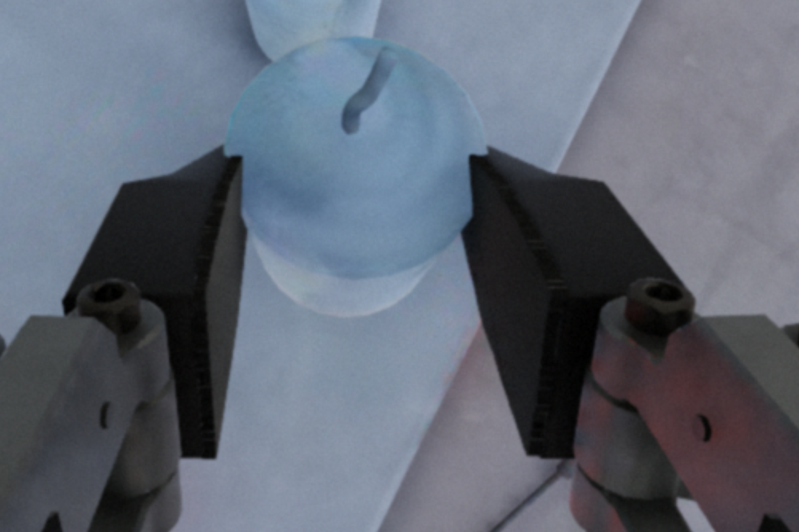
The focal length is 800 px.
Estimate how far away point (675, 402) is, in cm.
6.0
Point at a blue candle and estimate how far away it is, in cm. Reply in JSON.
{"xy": [377, 118], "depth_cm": 10.9}
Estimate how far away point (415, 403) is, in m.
0.19
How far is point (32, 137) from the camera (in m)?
0.21
